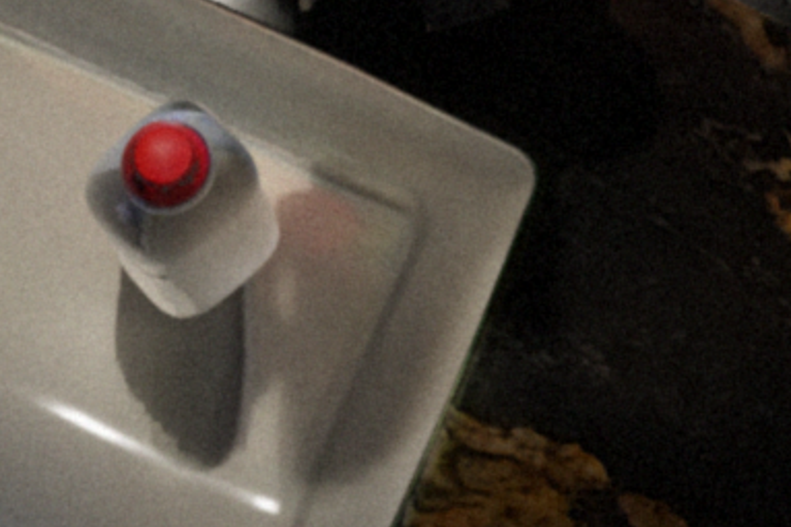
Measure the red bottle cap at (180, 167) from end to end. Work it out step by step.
Real size ≈ 4.0 cm
Opposite edges: (119, 167), (216, 167)
Size in the image = 216 - 119 = 97 px
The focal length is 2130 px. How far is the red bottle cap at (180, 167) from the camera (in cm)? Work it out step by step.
Depth = focal length × real size / size in the image = 2130 × 4.0 / 97 = 87.8 cm
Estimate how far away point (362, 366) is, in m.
1.11
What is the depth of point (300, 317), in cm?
111.6
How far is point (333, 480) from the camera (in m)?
1.11
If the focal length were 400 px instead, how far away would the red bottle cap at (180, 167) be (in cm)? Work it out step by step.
Depth = focal length × real size / size in the image = 400 × 4.0 / 97 = 16.5 cm
